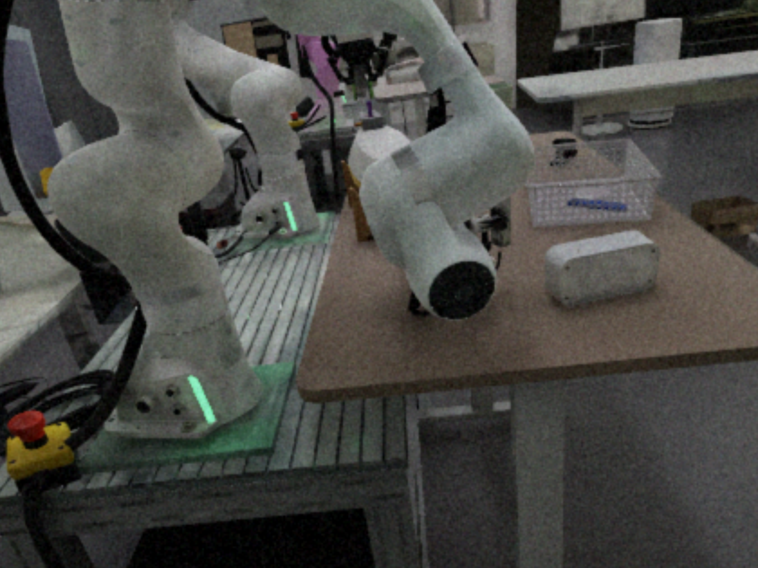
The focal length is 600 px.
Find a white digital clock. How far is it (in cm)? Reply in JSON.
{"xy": [616, 258], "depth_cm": 75.7}
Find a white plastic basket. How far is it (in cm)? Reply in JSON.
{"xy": [637, 174], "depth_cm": 110.9}
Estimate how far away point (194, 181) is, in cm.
75.1
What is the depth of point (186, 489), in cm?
79.7
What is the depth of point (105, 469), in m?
0.816
